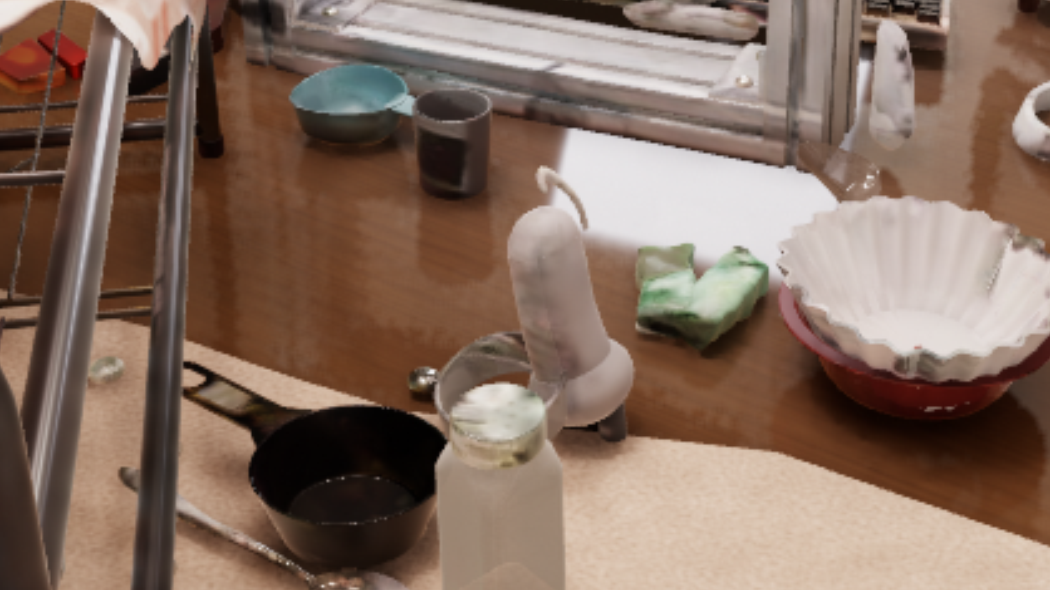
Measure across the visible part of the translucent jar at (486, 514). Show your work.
Real size: about 5.4 cm
Edge pixels: (437, 517), (562, 511)
Apparent size = sqrt((562 - 437)^2 + (517 - 511)^2) = 125 px
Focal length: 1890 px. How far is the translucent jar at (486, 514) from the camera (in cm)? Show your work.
Distance from the camera = focal length * real size / apparent size = 1890 * 5.4 / 125 = 81.6 cm
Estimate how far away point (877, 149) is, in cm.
125.2
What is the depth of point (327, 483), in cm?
91.6
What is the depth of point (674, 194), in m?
1.191
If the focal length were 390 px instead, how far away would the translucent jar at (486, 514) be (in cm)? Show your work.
Distance from the camera = focal length * real size / apparent size = 390 * 5.4 / 125 = 16.8 cm
